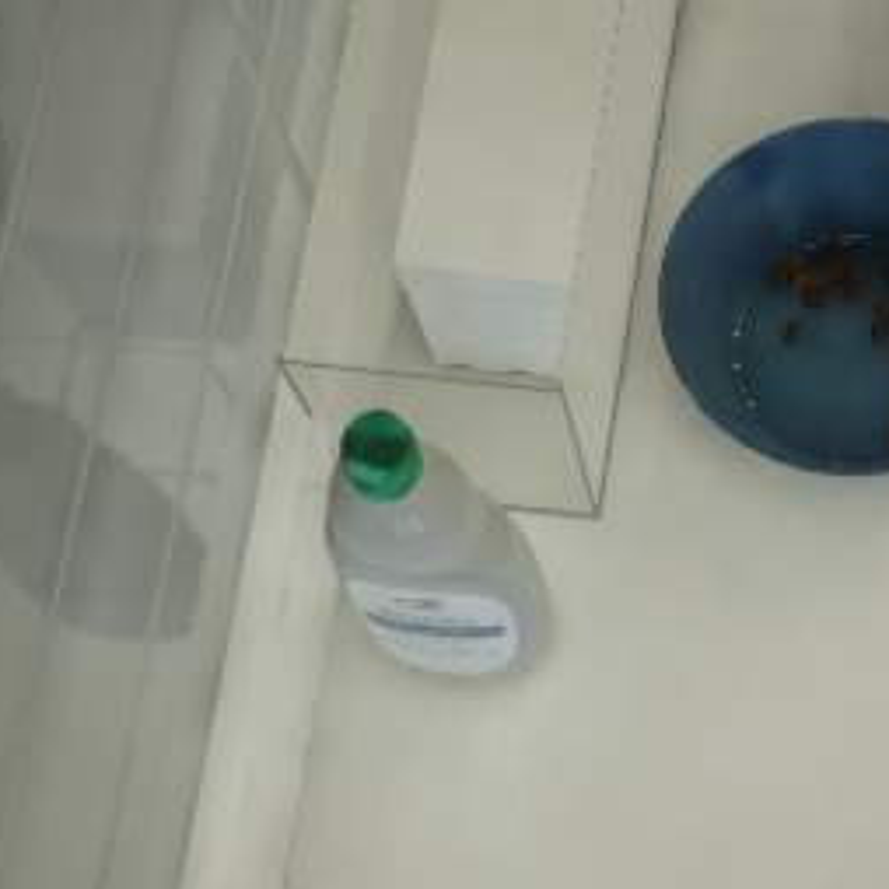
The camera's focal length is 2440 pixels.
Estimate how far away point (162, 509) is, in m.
0.904
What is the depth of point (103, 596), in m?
0.848
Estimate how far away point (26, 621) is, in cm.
77.7
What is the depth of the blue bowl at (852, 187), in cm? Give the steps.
True size ≈ 16.4 cm
Edges: (855, 119), (855, 475)
Size in the image = 475 − 119 = 356 px
Depth = focal length × true size / size in the image = 2440 × 16.4 / 356 = 112.4 cm
